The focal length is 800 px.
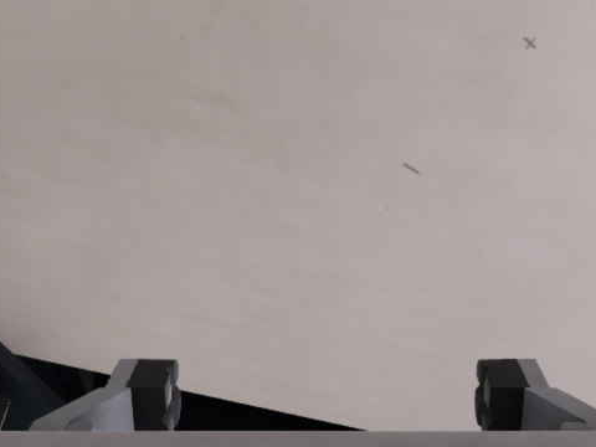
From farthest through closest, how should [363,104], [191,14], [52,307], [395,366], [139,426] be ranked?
[395,366], [52,307], [363,104], [191,14], [139,426]

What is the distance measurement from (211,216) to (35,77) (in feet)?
0.450

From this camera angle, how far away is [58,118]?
1.602ft

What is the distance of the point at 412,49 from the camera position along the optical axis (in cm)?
48.3

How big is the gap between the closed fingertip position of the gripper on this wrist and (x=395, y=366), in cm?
39.7

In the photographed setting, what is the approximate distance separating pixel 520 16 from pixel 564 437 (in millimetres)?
375

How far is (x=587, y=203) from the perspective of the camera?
0.543m

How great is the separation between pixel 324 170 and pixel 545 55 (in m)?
0.156

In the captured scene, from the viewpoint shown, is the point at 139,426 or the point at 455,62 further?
the point at 455,62

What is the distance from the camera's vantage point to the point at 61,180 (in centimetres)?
50.7

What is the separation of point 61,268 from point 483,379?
394mm

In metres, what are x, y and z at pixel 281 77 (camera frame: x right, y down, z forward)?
(-0.010, -0.089, 0.486)

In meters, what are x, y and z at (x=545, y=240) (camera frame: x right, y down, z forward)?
(0.174, 0.012, 0.555)

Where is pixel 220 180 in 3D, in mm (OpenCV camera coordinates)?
(-50, -28, 515)

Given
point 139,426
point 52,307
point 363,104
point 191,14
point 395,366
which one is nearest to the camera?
point 139,426

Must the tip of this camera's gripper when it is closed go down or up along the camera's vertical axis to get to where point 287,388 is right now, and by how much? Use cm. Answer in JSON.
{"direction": "down", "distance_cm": 8.2}

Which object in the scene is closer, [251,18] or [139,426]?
[139,426]

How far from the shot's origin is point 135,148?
0.501m

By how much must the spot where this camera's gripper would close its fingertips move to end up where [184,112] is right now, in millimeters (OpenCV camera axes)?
(-77, -110, 280)

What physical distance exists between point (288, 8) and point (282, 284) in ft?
0.626

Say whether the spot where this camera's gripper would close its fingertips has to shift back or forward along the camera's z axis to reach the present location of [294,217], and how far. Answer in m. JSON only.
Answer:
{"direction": "forward", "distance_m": 0.320}

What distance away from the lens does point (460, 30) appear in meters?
0.480

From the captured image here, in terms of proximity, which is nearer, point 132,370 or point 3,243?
point 132,370

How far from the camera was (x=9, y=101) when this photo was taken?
0.481 metres

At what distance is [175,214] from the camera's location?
20.63 inches

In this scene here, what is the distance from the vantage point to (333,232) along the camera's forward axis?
0.539m

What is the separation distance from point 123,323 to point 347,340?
16.0 centimetres
